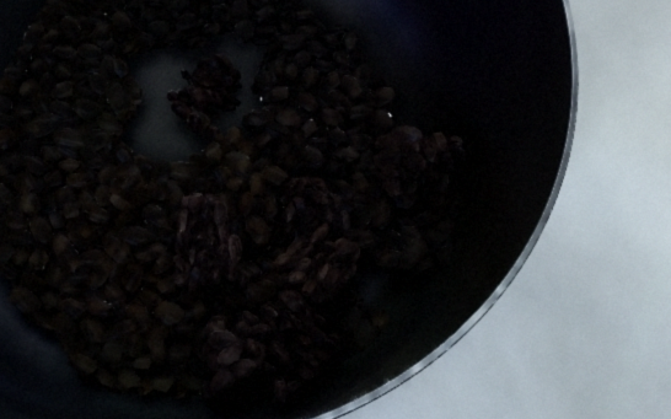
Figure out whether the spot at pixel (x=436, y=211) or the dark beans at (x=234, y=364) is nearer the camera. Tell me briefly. I'd say the dark beans at (x=234, y=364).
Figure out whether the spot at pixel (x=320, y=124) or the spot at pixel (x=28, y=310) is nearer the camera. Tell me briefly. I'd say the spot at pixel (x=28, y=310).
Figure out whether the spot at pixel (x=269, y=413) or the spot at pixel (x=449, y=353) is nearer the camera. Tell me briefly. I'd say the spot at pixel (x=269, y=413).
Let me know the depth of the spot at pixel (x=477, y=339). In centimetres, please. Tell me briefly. 27.7 cm, roughly.
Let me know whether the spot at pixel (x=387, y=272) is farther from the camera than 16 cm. Yes.
